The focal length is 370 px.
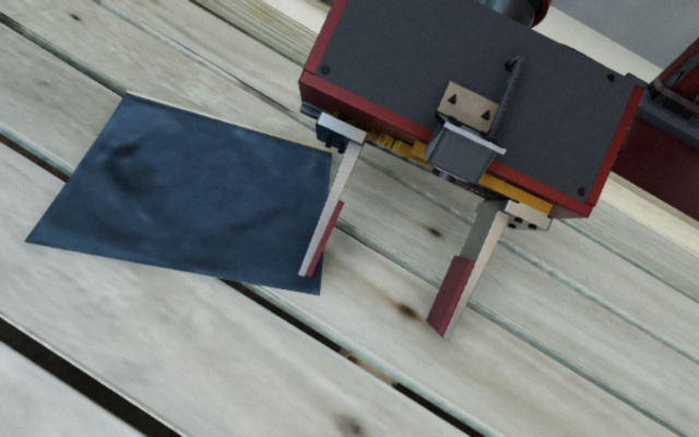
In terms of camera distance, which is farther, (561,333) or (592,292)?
(592,292)

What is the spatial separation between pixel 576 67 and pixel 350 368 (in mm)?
188

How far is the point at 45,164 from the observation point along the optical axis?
2.009 ft

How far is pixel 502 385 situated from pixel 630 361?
0.115 meters

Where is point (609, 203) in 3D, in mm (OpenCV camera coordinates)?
(260, -15, 371)

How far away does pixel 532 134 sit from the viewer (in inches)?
7.24

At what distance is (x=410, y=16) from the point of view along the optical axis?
0.180 metres

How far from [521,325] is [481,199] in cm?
10.8

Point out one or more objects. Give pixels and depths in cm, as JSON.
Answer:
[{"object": "dark blue-grey square sheet", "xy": [218, 193], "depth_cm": 22.1}]

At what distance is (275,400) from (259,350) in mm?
24

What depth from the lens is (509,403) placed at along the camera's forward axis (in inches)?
7.92

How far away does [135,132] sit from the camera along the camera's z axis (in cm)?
22.6

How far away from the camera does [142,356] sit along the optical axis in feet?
0.521

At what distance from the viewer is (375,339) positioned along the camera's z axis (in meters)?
0.198

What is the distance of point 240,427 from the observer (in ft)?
0.509

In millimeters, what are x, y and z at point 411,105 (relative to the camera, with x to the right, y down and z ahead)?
(30, -55, 180)

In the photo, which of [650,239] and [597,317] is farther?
[650,239]

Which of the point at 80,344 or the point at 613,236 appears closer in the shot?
the point at 80,344
